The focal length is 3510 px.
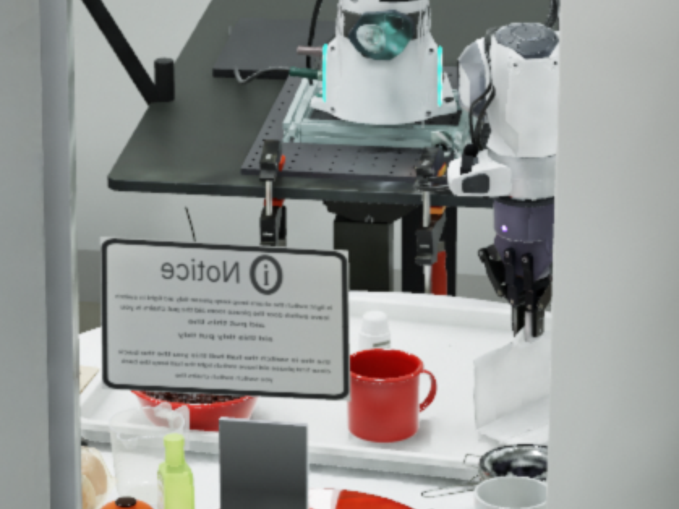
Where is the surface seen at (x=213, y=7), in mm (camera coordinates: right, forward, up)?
(-184, 5115, 361)

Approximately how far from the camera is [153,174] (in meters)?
4.43

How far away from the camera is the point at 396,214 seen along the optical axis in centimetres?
446.5

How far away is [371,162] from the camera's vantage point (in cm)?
444.6

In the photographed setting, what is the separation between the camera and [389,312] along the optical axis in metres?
4.25

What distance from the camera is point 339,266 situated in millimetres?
2654

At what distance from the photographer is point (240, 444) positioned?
106.98 inches

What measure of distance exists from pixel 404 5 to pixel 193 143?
0.34 meters

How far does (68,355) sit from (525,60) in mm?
1180

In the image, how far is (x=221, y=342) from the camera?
2693mm

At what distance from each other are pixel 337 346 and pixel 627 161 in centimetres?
26.2

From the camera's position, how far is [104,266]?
8.816 feet

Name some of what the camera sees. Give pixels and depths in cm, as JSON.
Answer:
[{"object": "white mug", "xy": [503, 500], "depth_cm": 361.9}, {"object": "green bottle", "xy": [175, 480], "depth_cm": 364.2}, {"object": "red mug", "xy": [376, 412], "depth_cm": 389.6}]

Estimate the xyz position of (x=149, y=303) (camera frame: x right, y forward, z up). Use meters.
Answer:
(-0.145, 2.692, -0.038)
